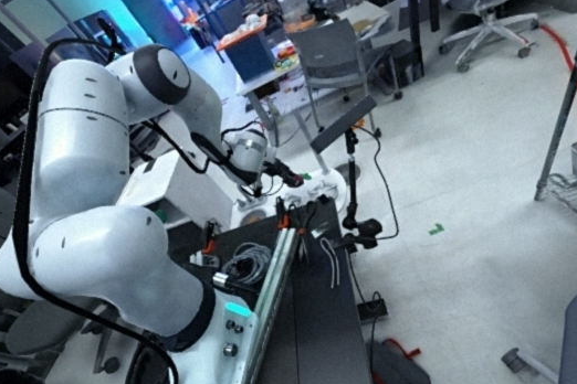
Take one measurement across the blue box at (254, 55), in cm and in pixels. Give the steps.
Actual size ≈ 31.0 cm
Edges: (233, 66), (270, 48)
Size in pixels = sqrt((270 - 233)^2 + (66 - 48)^2) = 41 px
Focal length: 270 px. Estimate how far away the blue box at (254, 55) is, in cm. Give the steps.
Distance from the camera = focal length * actual size / size in pixels = 270 * 31.0 / 41 = 204.1 cm
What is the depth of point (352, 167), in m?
0.601
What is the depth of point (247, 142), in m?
0.837
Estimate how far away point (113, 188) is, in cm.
41.9
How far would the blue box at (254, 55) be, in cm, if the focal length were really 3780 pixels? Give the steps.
Distance from the camera = focal length * actual size / size in pixels = 3780 * 31.0 / 41 = 2858.0 cm
